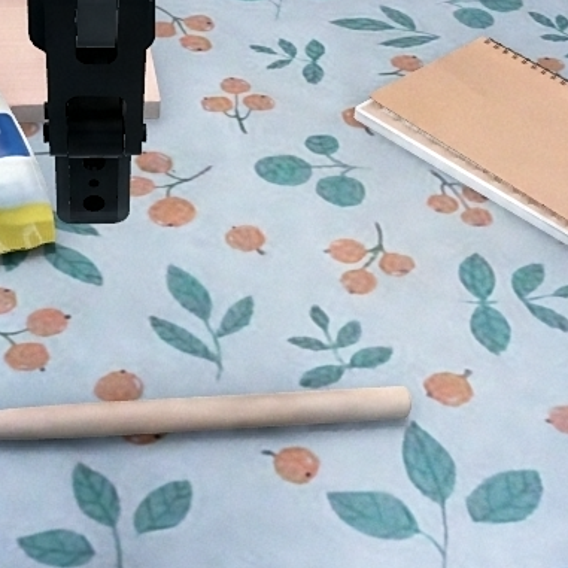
The wooden dowel seen at column 351, row 410 lies at roughly 23.2 inches from the camera.
The spot at pixel column 55, row 433 lies at roughly 22.2 inches from the camera.
The camera depth at the spot at pixel column 120, row 197 is 13.9 inches.
The spot at pixel column 456, row 38 has a depth from the camera of 34.8 inches.
The distance separating the wooden dowel seen at column 351, row 410 and the spot at pixel column 120, row 197 is roughly 10.5 inches.
In camera coordinates, the spot at pixel column 193, row 84 has a depth of 31.6 inches.
